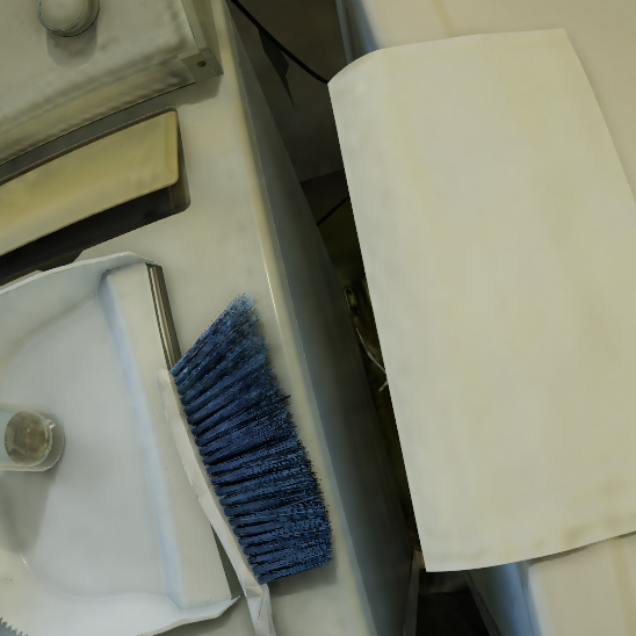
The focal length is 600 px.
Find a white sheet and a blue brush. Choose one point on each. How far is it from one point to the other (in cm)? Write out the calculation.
White sheet: at (582, 330), depth ≈ 28.0 cm
Blue brush: at (192, 412), depth ≈ 34.4 cm
Difference across the image ≈ 21.4 cm
Depth difference = 34.4 - 28.0 = 6.4 cm
Distance = √(difference across the image² + depth difference²) = √(21.4² + 6.4²) = 22.3 cm
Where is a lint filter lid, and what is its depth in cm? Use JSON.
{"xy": [29, 195], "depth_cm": 39.5}
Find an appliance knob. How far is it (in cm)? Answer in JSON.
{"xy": [60, 13], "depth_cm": 31.5}
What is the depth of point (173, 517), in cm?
35.5
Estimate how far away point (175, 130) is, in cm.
39.8
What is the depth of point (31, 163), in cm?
41.5
